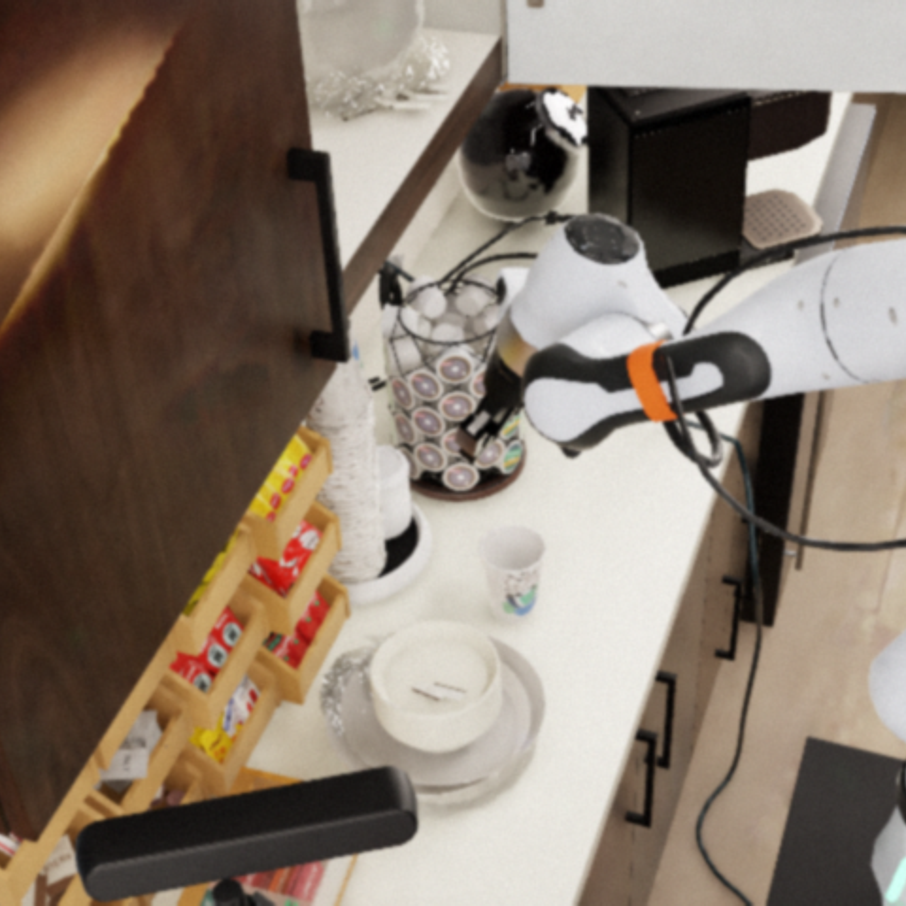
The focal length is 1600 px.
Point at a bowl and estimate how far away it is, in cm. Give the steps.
Pixel: (427, 654)
Edges: (436, 621), (436, 753)
Apparent size = 753 - 621 = 132 px
Physical size ~ 16.0 cm
Depth = focal length * physical size / apparent size = 1600 * 16.0 / 132 = 193.9 cm
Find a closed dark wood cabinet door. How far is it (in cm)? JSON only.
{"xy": [46, 380], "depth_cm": 104.4}
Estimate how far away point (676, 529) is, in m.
2.162
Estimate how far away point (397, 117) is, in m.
1.772
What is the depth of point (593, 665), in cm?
199.9
